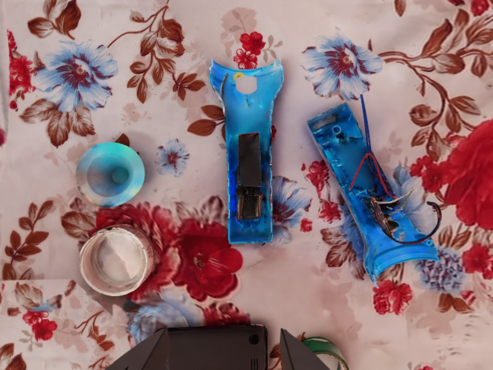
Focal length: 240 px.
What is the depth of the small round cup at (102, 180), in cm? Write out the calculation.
Physical span ~ 5.7 cm
Edges: (85, 198), (133, 150)
Apparent span = sqrt((133 - 85)**2 + (198 - 150)**2) = 68 px
Depth = focal length * physical span / apparent span = 240 * 5.7 / 68 = 20.1 cm
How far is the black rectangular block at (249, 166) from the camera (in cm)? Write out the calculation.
Physical span ~ 4.2 cm
Edges: (249, 133), (249, 186)
Apparent span = 186 - 133 = 53 px
Depth = focal length * physical span / apparent span = 240 * 4.2 / 53 = 19.0 cm
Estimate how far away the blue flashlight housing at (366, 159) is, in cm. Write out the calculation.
Physical span ~ 15.5 cm
Edges: (341, 103), (412, 260)
Apparent span = sqrt((412 - 341)**2 + (260 - 103)**2) = 172 px
Depth = focal length * physical span / apparent span = 240 * 15.5 / 172 = 21.6 cm
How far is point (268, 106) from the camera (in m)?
0.211
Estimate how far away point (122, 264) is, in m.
0.226
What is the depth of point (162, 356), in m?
0.086
